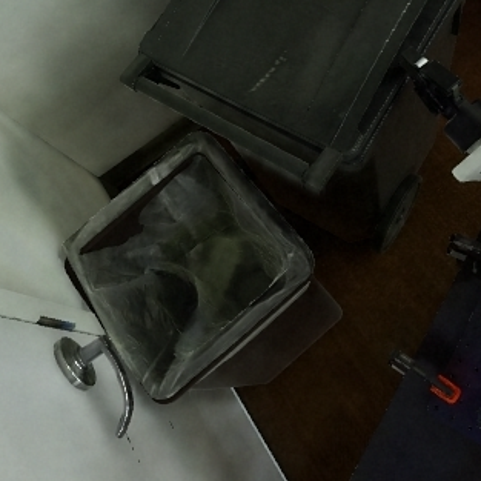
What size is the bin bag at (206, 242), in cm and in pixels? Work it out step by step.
Real span ≈ 38.2 cm
Edge pixels: (106, 329), (262, 194)
Span in the image = √((262 − 106)² + (329 − 194)²) = 206 px
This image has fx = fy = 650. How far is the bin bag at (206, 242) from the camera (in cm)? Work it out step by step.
Depth = focal length × real span ÷ span in the image = 650 × 38.2 ÷ 206 = 120.5 cm
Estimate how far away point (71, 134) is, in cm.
178.6
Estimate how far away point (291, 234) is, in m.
1.173
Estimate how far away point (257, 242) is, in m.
1.564
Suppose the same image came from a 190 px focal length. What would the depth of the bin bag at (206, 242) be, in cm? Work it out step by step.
Depth = focal length × real span ÷ span in the image = 190 × 38.2 ÷ 206 = 35.2 cm
